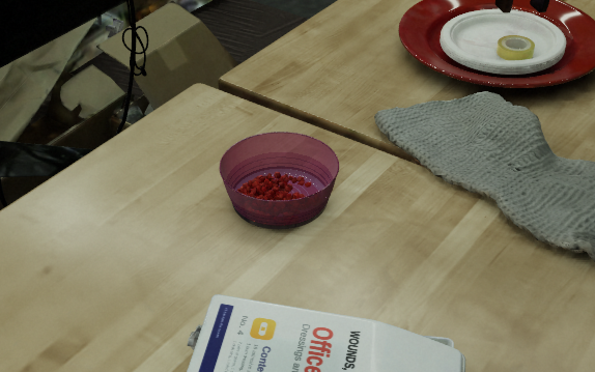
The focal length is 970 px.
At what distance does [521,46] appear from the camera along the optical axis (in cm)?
120.7

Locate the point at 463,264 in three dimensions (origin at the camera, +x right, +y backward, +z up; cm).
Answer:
(15.6, -91.5, -7.4)

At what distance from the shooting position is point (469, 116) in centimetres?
109.7

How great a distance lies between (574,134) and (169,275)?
1.601ft

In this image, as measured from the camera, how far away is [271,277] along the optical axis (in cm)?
90.3

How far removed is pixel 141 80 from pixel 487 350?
1832mm

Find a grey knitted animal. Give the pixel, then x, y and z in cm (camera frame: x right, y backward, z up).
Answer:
(526, 177), at (23.6, -100.3, 0.9)

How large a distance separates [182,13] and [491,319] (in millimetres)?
2037

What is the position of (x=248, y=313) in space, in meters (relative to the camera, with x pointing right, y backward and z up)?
(-0.038, -0.752, -0.098)

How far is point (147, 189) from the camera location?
1.01 m

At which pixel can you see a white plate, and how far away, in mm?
(466, 33), 1249 mm

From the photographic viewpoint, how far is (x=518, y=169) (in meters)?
1.01

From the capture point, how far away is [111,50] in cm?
256.3

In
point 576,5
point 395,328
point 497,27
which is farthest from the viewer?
point 576,5

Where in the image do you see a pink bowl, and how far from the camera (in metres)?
[317,164], 1.010 metres

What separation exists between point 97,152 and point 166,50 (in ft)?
5.19

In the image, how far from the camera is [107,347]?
2.732ft

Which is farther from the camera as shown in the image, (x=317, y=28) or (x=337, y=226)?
(x=317, y=28)

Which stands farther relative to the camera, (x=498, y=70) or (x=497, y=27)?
(x=497, y=27)

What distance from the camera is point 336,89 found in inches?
46.01
